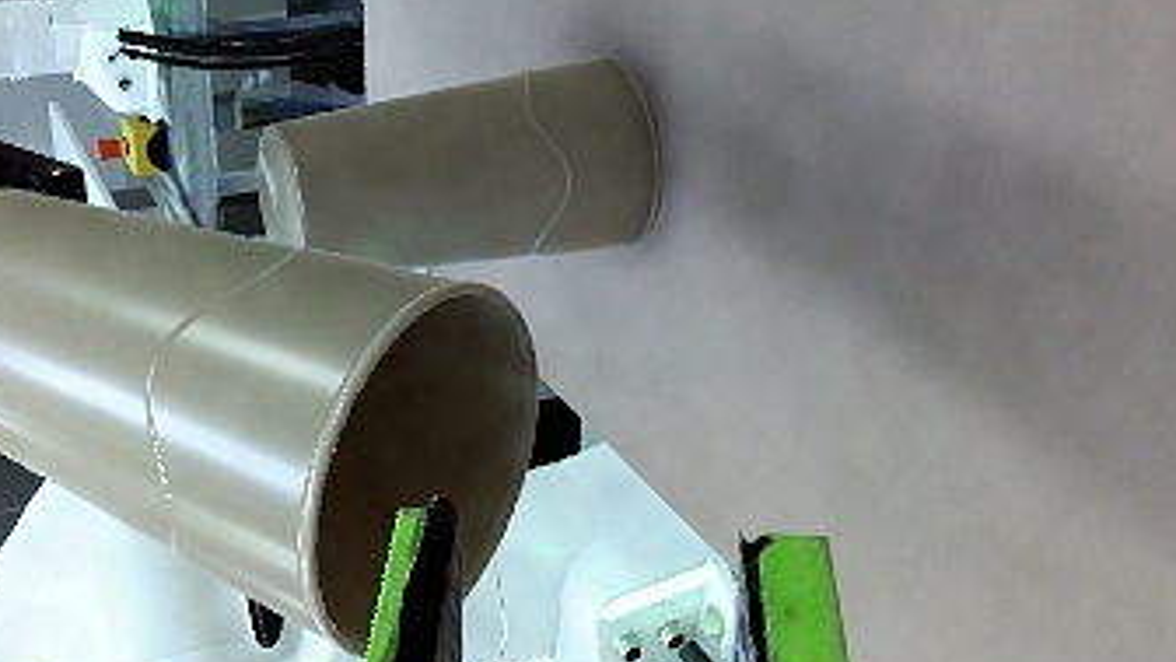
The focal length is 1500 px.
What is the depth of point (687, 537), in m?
0.91
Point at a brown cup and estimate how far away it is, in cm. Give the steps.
Location: (15, 338)
Endpoints: (128, 525), (289, 245)
Span in the image = √((289 − 128)² + (525 − 245)²) = 323 px
Real span ≈ 7.6 cm
Depth = focal length × real span / span in the image = 1500 × 7.6 / 323 = 35.3 cm
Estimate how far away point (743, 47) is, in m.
0.58
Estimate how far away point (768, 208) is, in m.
0.58
